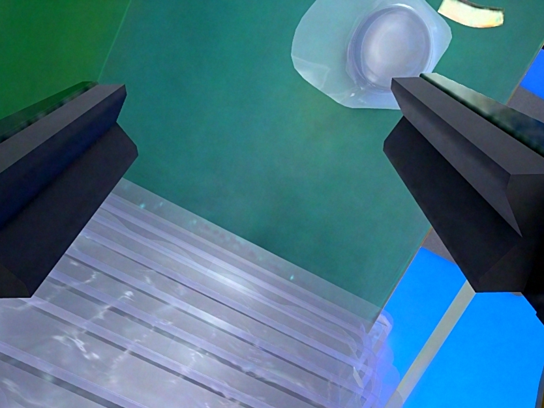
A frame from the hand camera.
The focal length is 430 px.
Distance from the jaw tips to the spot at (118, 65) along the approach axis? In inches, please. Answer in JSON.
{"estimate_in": 8.7}
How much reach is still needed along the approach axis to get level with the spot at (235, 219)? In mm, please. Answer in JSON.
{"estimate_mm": 182}
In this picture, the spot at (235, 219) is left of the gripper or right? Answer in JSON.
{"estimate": "left"}
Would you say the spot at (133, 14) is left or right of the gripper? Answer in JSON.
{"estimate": "left"}
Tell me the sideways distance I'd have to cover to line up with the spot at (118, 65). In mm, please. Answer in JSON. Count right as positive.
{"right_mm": -114}
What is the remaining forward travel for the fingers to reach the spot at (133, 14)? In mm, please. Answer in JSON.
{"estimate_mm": 234}
